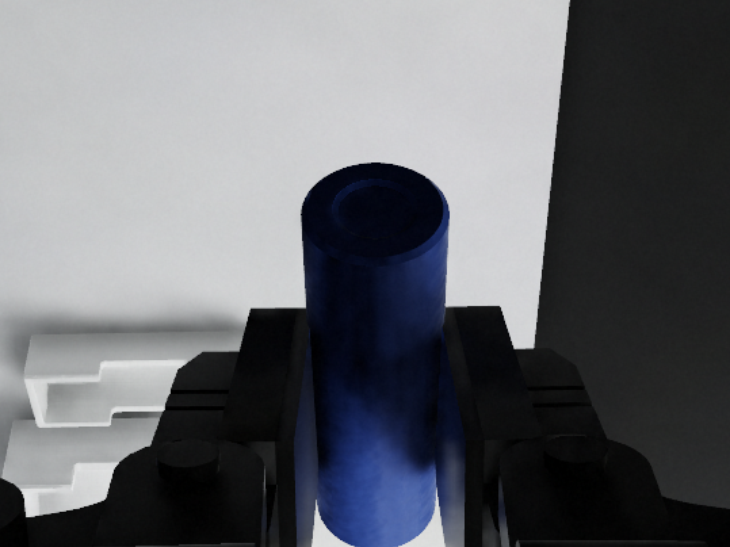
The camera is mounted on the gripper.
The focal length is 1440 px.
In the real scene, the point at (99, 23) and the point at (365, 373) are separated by 0.150 m, point to point.
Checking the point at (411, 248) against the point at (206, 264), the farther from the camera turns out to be the point at (206, 264).
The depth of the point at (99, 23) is 0.274 m.
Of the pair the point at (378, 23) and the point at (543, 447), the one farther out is the point at (378, 23).
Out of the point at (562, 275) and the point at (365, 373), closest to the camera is the point at (365, 373).
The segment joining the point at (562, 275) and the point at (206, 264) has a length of 0.082 m.
